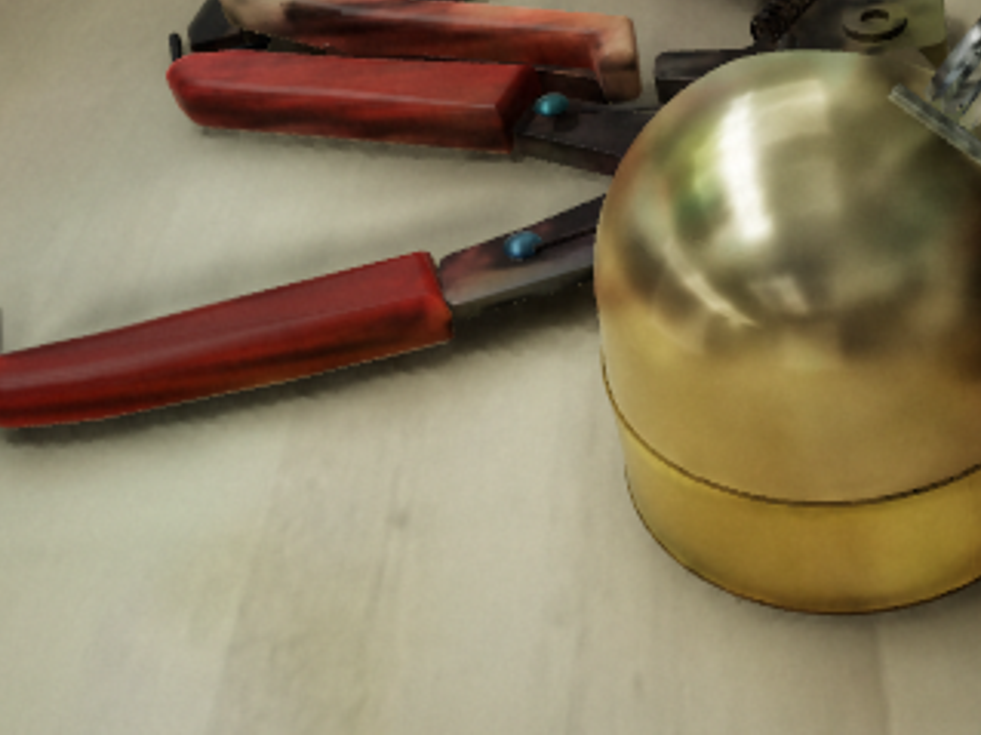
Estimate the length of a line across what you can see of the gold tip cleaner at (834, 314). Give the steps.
Physical span ~ 7.5 cm
Edge pixels: (834, 52), (834, 615)
Span in pixels = 615 - 52 = 563 px
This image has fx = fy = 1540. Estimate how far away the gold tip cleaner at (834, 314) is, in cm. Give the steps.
Depth = focal length * physical span / span in pixels = 1540 * 7.5 / 563 = 20.5 cm
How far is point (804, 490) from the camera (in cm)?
19.6
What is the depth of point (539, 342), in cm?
26.5
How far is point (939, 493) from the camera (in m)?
0.20
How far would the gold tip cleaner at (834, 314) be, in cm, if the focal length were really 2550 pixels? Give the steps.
Depth = focal length * physical span / span in pixels = 2550 * 7.5 / 563 = 34.0 cm
